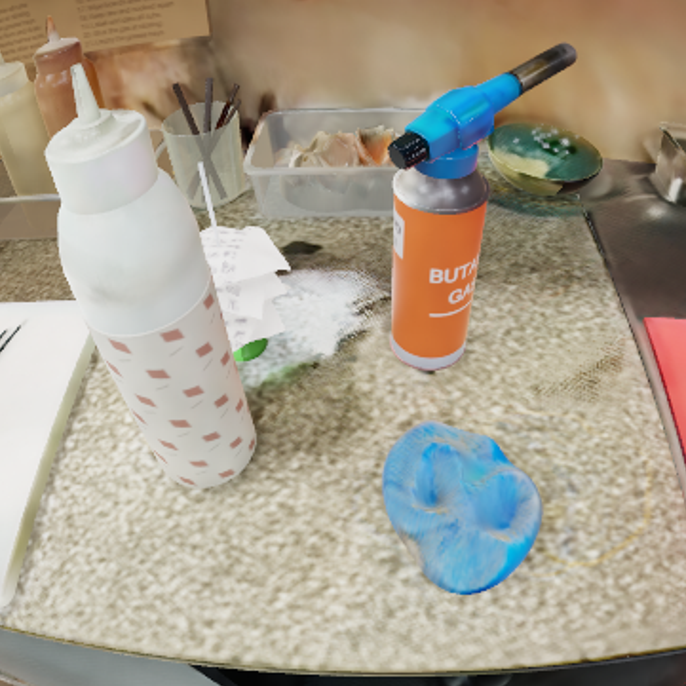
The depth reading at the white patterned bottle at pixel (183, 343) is thirty-one centimetres.
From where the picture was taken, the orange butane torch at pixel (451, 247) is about thirty-nine centimetres away.
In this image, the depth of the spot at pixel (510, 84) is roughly thirty-five centimetres.
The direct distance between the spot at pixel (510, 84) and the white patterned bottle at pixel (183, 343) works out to twenty-six centimetres.
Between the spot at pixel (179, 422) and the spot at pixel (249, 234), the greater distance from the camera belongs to the spot at pixel (249, 234).
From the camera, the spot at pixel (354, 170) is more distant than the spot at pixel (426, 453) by eighteen centimetres.
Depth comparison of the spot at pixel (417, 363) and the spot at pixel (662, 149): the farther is the spot at pixel (662, 149).
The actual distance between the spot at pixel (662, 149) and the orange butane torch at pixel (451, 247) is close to forty-seven centimetres.
